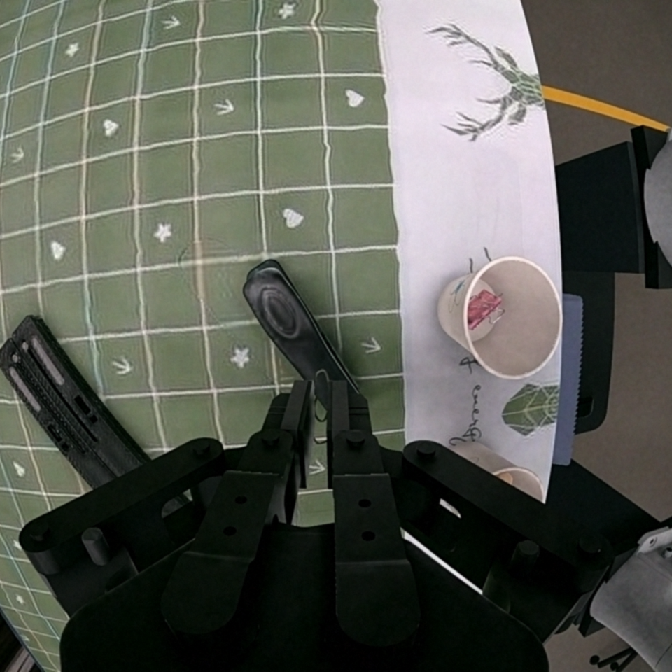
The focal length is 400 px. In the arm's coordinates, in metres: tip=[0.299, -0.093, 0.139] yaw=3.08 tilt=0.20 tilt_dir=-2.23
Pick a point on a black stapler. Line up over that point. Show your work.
Black stapler: at (306, 341)
Where the gripper would land: (310, 353)
Offset right in the picture ≈ -0.002 m
Offset up in the picture ≈ 0.008 m
Picture right, in the arm's axes = (cos(yaw), sin(yaw)) = (cos(3.08), sin(3.08)) = (-0.998, 0.062)
Picture up, in the arm's axes = (-sin(yaw), cos(yaw)) = (-0.062, -0.998)
Move = offset right × picture right + offset up × picture up = -0.002 × (-0.998, 0.062) + 0.008 × (-0.062, -0.998) = (0.002, -0.008) m
New position = tip + move = (0.299, -0.093) + (0.002, -0.008) = (0.301, -0.101) m
Length of the move = √(0.002² + (-0.008)²) = 0.008 m
Already lined up (within 0.02 m)? 0.008 < 0.02, so yes
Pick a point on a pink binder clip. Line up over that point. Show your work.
Pink binder clip: at (479, 306)
Where the gripper would land: (310, 353)
Offset right in the picture ≈ 0.131 m
Offset up in the picture ≈ 0.026 m
Picture right, in the arm's axes = (cos(yaw), sin(yaw)) = (cos(3.08), sin(3.08)) = (-0.998, 0.062)
Picture up, in the arm's axes = (-sin(yaw), cos(yaw)) = (-0.062, -0.998)
Move = offset right × picture right + offset up × picture up = 0.131 × (-0.998, 0.062) + 0.026 × (-0.062, -0.998) = (-0.132, -0.018) m
New position = tip + move = (0.299, -0.093) + (-0.132, -0.018) = (0.167, -0.111) m
Length of the move = √((-0.132)² + (-0.018)²) = 0.133 m
Already lined up (within 0.02 m)? 0.133 ≥ 0.02, so no
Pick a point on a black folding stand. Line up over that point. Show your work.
Black folding stand: at (98, 435)
Where the gripper would land: (310, 353)
Offset right in the picture ≈ -0.175 m
Offset up in the picture ≈ -0.072 m
Picture right, in the arm's axes = (cos(yaw), sin(yaw)) = (cos(3.08), sin(3.08)) = (-0.998, 0.062)
Picture up, in the arm's axes = (-sin(yaw), cos(yaw)) = (-0.062, -0.998)
Move = offset right × picture right + offset up × picture up = -0.175 × (-0.998, 0.062) + (-0.072) × (-0.062, -0.998) = (0.179, 0.061) m
New position = tip + move = (0.299, -0.093) + (0.179, 0.061) = (0.478, -0.032) m
Length of the move = √(0.179² + 0.061²) = 0.189 m
Already lined up (within 0.02 m)? 0.189 ≥ 0.02, so no
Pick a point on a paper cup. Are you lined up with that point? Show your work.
Paper cup: at (528, 342)
Where the gripper would land: (310, 353)
Offset right in the picture ≈ 0.152 m
Offset up in the picture ≈ 0.004 m
Picture right, in the arm's axes = (cos(yaw), sin(yaw)) = (cos(3.08), sin(3.08)) = (-0.998, 0.062)
Picture up, in the arm's axes = (-sin(yaw), cos(yaw)) = (-0.062, -0.998)
Move = offset right × picture right + offset up × picture up = 0.152 × (-0.998, 0.062) + 0.004 × (-0.062, -0.998) = (-0.152, 0.005) m
New position = tip + move = (0.299, -0.093) + (-0.152, 0.005) = (0.147, -0.088) m
Length of the move = √((-0.152)² + 0.005²) = 0.152 m
Lined up (within 0.02 m)? 0.152 ≥ 0.02, so no
